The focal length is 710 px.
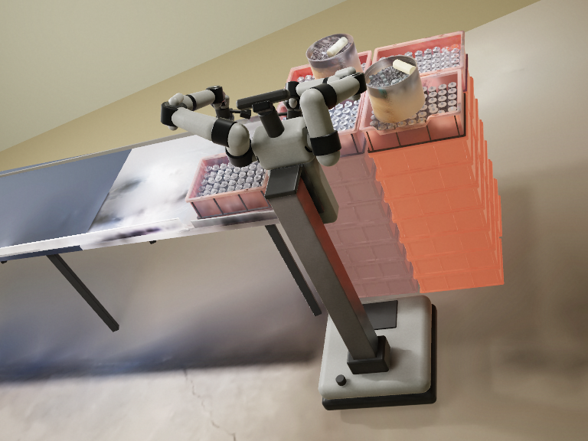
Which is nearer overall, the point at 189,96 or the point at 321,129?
the point at 321,129

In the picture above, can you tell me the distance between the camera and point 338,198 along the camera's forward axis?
3034mm

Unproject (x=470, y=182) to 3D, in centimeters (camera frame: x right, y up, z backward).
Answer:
(70.8, 15.2, -284.2)

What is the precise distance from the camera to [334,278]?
8.351ft

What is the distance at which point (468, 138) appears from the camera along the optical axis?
8.804ft

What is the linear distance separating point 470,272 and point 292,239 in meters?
1.129

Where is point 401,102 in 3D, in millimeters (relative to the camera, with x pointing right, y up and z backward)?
(405, 445, -2667)

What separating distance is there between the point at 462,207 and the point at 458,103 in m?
0.503

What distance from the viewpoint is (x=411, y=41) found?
308.0cm

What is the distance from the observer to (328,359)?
10.011ft

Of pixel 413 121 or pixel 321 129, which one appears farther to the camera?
pixel 413 121

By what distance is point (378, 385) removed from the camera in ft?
9.440

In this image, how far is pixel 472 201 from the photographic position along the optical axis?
291.5cm

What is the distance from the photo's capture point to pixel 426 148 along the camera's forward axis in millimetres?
2758

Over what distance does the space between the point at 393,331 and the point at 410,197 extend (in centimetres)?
58.1

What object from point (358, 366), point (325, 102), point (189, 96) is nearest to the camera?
point (325, 102)

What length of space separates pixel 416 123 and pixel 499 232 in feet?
3.251

